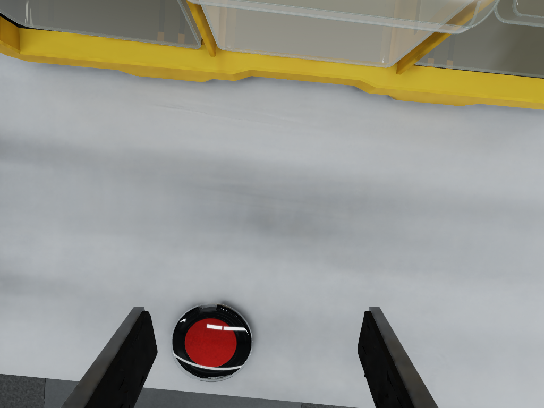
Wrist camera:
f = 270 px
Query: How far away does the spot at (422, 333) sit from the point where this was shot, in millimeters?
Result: 213
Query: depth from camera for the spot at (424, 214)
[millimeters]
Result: 205
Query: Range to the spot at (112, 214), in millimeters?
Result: 199
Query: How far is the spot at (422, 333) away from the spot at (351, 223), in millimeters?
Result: 106
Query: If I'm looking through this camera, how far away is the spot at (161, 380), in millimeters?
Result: 211
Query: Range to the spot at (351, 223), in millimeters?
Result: 204
